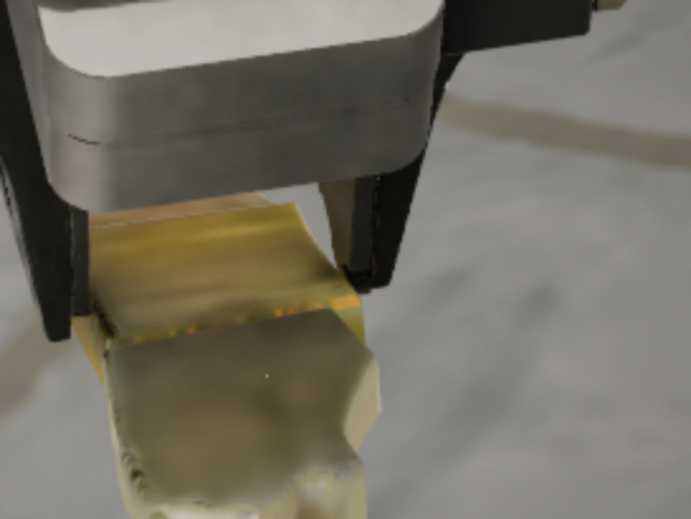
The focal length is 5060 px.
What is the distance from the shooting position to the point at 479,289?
4.525ft

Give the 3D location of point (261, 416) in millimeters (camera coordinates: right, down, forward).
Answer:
(-10, 18, 594)

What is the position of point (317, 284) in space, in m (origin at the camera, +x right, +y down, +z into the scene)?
(-0.003, 0.003, 0.627)

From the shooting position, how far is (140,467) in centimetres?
58.7

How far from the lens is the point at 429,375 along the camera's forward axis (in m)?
1.34

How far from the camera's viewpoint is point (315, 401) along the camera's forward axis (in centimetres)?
59.6

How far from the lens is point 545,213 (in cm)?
141.5

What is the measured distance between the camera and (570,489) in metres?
1.29

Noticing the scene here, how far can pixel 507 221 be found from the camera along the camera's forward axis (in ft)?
4.63

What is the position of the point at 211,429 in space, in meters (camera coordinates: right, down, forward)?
(-0.016, 0.020, 0.593)

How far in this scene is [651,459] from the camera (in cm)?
130.1

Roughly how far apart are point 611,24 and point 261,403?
0.93 metres

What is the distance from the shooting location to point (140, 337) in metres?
0.62

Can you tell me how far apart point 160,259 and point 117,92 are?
12.6 centimetres
